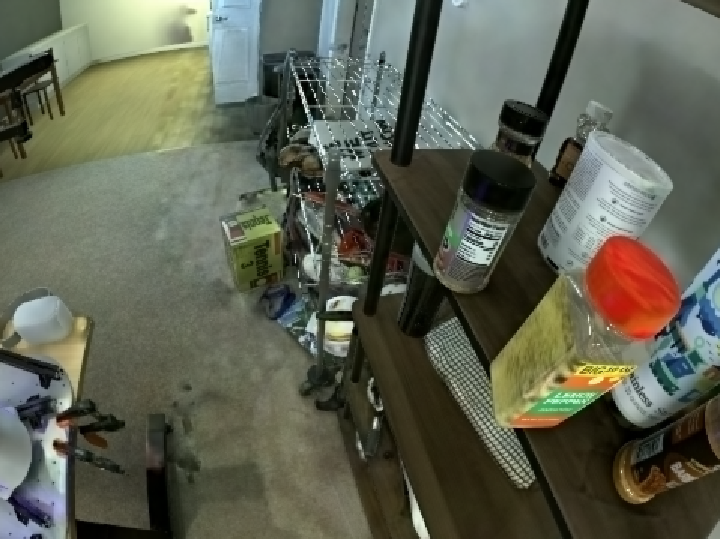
Is the surface at (408, 159) farther from the camera than the yellow spice jar at (592, 362), or is it the other way around?
surface at (408, 159)

Range to the surface at (468, 24)? [millimetres] Number only.
747

Where along the depth axis is the surface at (352, 466), counting from the camera? [millimetres] Number only.
1094

If you measured straight from the surface at (340, 491) to the yellow spice jar at (592, 362) with a ruler, what would you get? [millimetres] Number only.
1178

closer to camera: the surface at (472, 38) or the surface at (340, 491)?
surface at (472, 38)

Please compare the surface at (274, 162) and the surface at (350, 379) and say which is nearer to the camera.
surface at (350, 379)

